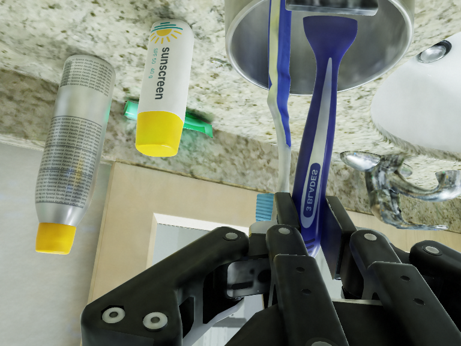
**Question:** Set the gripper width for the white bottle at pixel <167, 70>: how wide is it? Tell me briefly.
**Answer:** Best guess: 1.5 in.

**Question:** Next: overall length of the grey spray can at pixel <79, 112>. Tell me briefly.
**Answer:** Somewhere around 6.6 in.

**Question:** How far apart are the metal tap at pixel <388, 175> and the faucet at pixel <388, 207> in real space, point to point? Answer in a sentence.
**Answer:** It comes to 2.0 in.

